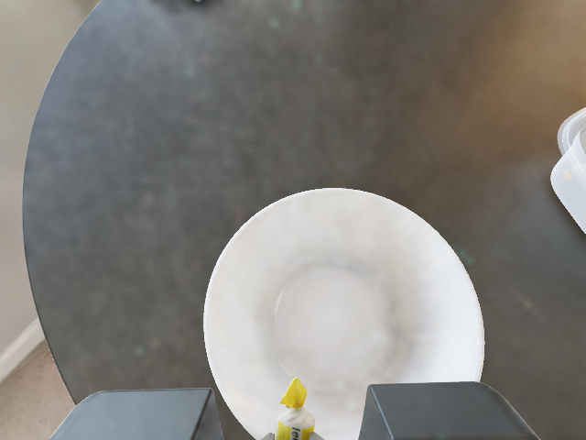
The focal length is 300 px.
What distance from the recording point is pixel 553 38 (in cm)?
38.0

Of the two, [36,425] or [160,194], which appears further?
[36,425]

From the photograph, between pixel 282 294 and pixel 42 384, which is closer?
pixel 282 294

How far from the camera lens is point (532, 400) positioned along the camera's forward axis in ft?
0.728

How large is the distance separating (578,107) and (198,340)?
0.458m

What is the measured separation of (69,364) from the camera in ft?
0.804

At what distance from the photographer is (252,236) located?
8.28 inches

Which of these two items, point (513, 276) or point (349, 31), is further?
point (349, 31)

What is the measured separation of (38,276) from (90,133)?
166 millimetres

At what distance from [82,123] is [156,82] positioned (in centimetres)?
9.7

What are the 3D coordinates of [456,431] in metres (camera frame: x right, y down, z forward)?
(0.021, 0.027, 0.038)

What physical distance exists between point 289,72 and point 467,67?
0.704 feet

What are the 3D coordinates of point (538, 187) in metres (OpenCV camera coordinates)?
(0.239, -0.032, 0.294)

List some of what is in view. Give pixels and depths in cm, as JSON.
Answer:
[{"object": "sweet", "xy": [296, 417], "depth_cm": 13.4}]

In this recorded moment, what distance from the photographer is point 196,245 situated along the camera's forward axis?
0.930 feet

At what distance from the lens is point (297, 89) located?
36.2cm

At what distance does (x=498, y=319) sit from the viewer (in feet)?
0.806

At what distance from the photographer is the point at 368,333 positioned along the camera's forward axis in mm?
238
